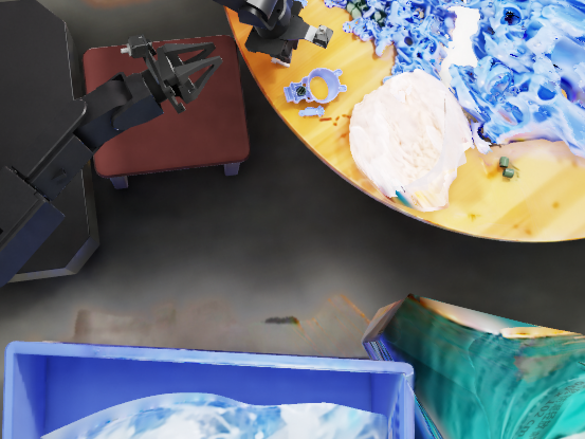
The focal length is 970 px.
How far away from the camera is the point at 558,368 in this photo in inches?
73.65

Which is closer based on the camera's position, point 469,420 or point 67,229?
point 469,420

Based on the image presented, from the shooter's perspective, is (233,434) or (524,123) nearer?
(524,123)

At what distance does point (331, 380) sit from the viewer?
2.37m

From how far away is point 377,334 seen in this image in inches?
82.83

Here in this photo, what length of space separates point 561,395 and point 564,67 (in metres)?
0.60

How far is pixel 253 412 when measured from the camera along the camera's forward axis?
207.6 cm

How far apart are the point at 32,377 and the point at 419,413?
0.84 metres

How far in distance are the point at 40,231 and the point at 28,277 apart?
759 mm

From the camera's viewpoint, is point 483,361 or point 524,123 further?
point 483,361

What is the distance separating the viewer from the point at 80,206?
2.13m

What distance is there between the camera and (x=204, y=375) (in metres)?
2.35

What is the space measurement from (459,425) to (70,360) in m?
0.94

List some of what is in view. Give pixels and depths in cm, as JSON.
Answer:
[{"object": "blue toy body shell", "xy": [332, 94], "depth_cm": 169.8}]

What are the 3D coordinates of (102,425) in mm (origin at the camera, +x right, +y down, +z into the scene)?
(-407, 441, 2094)

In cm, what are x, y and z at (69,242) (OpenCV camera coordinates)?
(-48.4, 5.0, 212.2)

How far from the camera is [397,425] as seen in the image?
6.748 ft

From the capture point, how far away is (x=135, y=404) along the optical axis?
6.796 feet
